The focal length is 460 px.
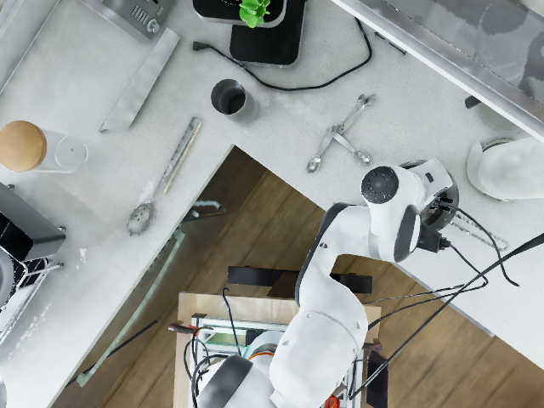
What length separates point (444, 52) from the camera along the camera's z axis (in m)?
0.60

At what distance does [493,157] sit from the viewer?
1.00 m

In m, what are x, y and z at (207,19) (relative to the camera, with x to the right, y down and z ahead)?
(-0.122, -0.351, 0.882)

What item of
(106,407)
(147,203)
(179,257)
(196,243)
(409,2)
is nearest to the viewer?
(409,2)

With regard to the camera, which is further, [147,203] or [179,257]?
[179,257]

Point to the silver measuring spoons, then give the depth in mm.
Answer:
(313, 166), 1177 mm

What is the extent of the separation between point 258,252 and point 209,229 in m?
0.44

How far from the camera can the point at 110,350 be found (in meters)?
1.35

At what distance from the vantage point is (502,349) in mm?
1988

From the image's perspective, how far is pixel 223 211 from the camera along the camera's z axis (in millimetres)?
1593

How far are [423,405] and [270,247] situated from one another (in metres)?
0.97

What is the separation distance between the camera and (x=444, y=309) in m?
2.02

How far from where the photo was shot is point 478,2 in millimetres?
448

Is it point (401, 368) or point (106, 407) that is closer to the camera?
point (401, 368)

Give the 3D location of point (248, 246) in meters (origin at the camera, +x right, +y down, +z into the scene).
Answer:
(-0.108, 0.198, 2.139)

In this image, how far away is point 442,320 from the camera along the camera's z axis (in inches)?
79.59

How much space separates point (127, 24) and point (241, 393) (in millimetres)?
882

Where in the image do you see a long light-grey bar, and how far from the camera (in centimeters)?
[135, 90], 120.1 centimeters

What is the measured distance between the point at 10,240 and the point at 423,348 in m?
1.68
